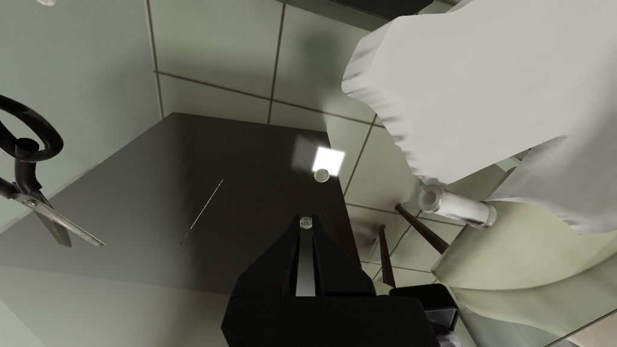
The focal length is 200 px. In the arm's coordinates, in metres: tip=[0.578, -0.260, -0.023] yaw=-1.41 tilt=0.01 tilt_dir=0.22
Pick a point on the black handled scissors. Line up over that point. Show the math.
Black handled scissors: pixel (23, 182)
Going straight down, the gripper lands at: (306, 208)
Error right in the picture: about -0.202 m
Error up in the picture: about 0.031 m
Picture right, in the arm's axes = (cos(yaw), sin(yaw)) = (cos(-1.41), sin(-1.41)) = (0.160, -0.987)
Picture up, in the arm's axes = (-sin(yaw), cos(yaw)) = (0.987, 0.160)
Move = error right * picture right + error up * picture up = -0.202 * (0.160, -0.987) + 0.031 * (0.987, 0.160) = (-0.002, 0.204) m
New position = tip + move = (0.578, -0.260) + (-0.002, 0.204) = (0.576, -0.056) m
Distance to move = sqrt((-0.002)^2 + 0.204^2) = 0.204 m
Lined up already (within 0.02 m)? 0.204 >= 0.02, so no
